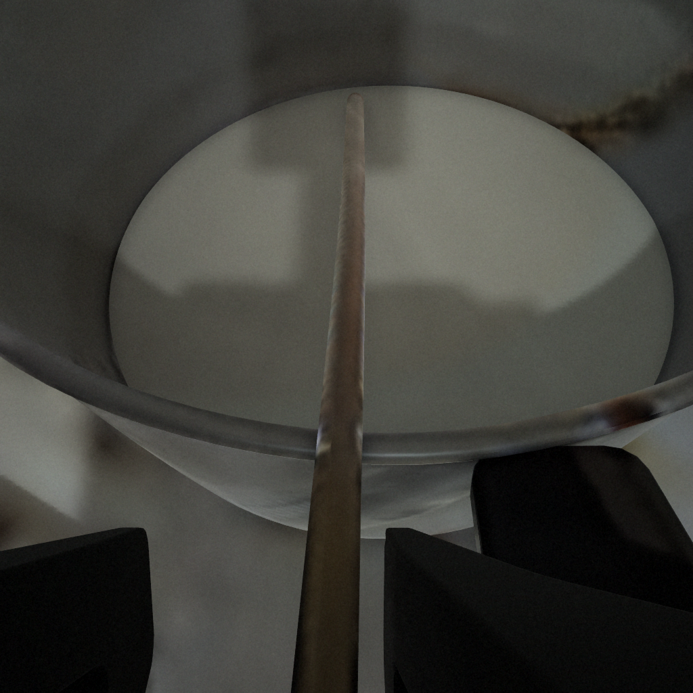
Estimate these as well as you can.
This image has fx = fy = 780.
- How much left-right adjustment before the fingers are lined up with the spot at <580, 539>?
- 3.5 centimeters right
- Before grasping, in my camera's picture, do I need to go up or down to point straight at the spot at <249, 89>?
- up
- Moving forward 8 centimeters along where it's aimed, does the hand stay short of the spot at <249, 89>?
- yep
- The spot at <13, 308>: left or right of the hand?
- left
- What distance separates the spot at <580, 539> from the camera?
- roughly 9.0 centimeters
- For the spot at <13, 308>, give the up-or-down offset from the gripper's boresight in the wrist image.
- 1.5 centimeters up
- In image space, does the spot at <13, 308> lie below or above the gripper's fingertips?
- above
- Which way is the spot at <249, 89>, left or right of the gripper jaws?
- left
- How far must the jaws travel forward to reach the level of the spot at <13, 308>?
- roughly 7.4 centimeters
